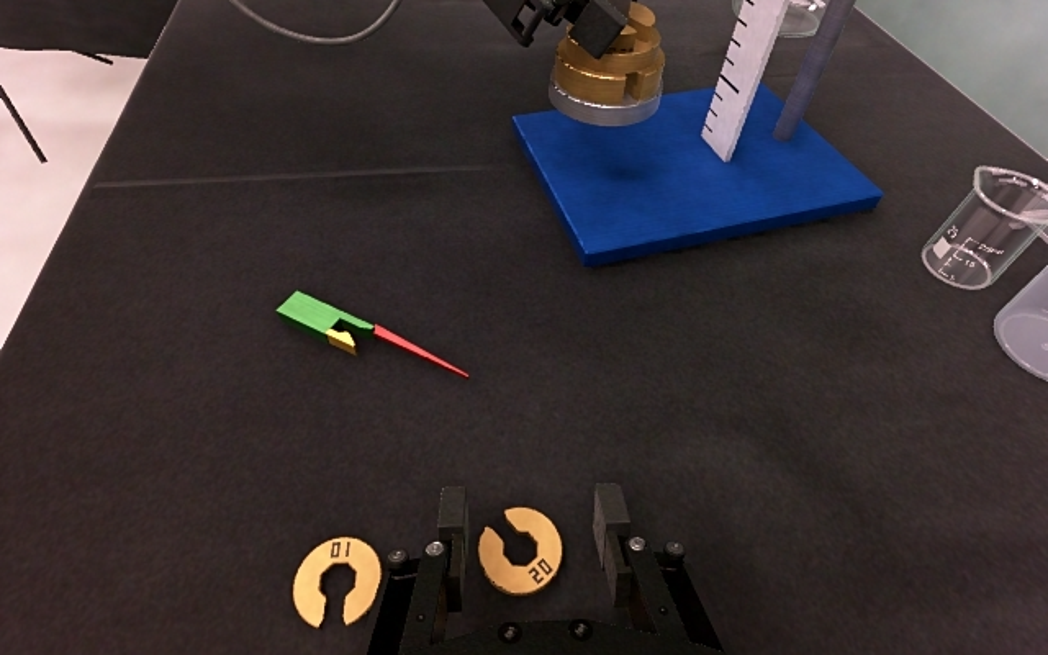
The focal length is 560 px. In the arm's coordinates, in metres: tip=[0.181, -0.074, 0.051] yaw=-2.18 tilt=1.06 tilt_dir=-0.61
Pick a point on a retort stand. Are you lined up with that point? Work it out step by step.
Retort stand: at (665, 200)
Going straight down, the gripper lands at: (528, 541)
Offset right in the image ≈ 0.082 m
Offset up in the image ≈ 0.174 m
Image right, in the arm's axes = (cos(yaw), sin(yaw)) = (cos(-2.18), sin(-2.18)) = (-0.572, -0.820)
Image up, in the arm's axes = (-sin(yaw), cos(yaw)) = (0.820, -0.572)
Move = offset right * image right + offset up * image up = 0.082 * (-0.572, -0.820) + 0.174 * (0.820, -0.572) = (0.096, -0.167) m
New position = tip + move = (0.181, -0.074) + (0.096, -0.167) = (0.277, -0.241) m
Distance to move = sqrt(0.096^2 + (-0.167)^2) = 0.193 m
Lined up (within 0.02 m)? 0.193 >= 0.02, so no
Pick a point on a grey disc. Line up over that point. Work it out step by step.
Grey disc: at (569, 100)
Going straight down, the gripper lands at: (528, 541)
Offset right in the image ≈ 0.026 m
Offset up in the image ≈ 0.184 m
Image right, in the arm's axes = (cos(yaw), sin(yaw)) = (cos(-2.18), sin(-2.18)) = (-0.572, -0.820)
Image up, in the arm's axes = (-sin(yaw), cos(yaw)) = (0.820, -0.572)
Move = offset right * image right + offset up * image up = 0.026 * (-0.572, -0.820) + 0.184 * (0.820, -0.572) = (0.136, -0.127) m
New position = tip + move = (0.181, -0.074) + (0.136, -0.127) = (0.317, -0.201) m
Distance to move = sqrt(0.136^2 + (-0.127)^2) = 0.186 m
Lined up before moving (within 0.02 m)? 0.186 >= 0.02, so no
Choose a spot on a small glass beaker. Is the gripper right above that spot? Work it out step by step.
Small glass beaker: at (953, 257)
Going straight down, the gripper lands at: (528, 541)
Offset right in the image ≈ 0.218 m
Offset up in the image ≈ 0.128 m
Image right, in the arm's axes = (cos(yaw), sin(yaw)) = (cos(-2.18), sin(-2.18)) = (-0.572, -0.820)
Image up, in the arm's axes = (-sin(yaw), cos(yaw)) = (0.820, -0.572)
Move = offset right * image right + offset up * image up = 0.218 * (-0.572, -0.820) + 0.128 * (0.820, -0.572) = (-0.020, -0.252) m
New position = tip + move = (0.181, -0.074) + (-0.020, -0.252) = (0.161, -0.326) m
Distance to move = sqrt((-0.020)^2 + (-0.252)^2) = 0.253 m
Lined up (within 0.02 m)? 0.253 >= 0.02, so no
